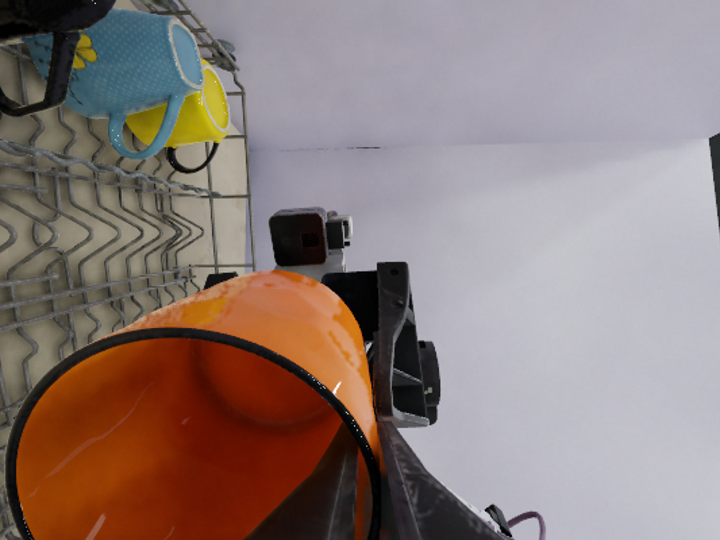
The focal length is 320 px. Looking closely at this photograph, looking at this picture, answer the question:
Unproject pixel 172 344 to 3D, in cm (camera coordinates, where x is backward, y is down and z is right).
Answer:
(-13.2, 3.1, -7.6)

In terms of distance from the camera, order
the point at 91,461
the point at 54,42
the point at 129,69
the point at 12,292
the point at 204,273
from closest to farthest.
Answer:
the point at 91,461
the point at 54,42
the point at 12,292
the point at 129,69
the point at 204,273

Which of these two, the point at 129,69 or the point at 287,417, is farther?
the point at 129,69

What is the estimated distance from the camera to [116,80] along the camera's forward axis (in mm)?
265

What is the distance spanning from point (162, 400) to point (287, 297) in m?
0.073

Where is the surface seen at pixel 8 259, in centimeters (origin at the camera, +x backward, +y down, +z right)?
(-24.5, -0.7, -26.5)

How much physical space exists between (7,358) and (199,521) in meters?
0.246

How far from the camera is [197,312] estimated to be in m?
0.080

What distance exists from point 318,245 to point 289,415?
0.135 m

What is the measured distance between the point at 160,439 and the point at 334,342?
8.5 centimetres

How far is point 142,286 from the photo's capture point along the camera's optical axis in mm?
385

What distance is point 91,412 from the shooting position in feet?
0.314

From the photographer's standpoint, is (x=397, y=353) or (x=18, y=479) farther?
(x=397, y=353)

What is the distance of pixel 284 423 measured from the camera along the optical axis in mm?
161

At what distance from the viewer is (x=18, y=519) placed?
0.077 m

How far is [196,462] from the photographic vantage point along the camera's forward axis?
13.0 centimetres

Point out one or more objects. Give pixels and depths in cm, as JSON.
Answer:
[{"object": "blue cup", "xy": [122, 58], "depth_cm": 25.8}, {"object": "grey dish rack", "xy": [226, 46], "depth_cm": 41.5}]

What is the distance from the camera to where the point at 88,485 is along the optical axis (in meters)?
0.095
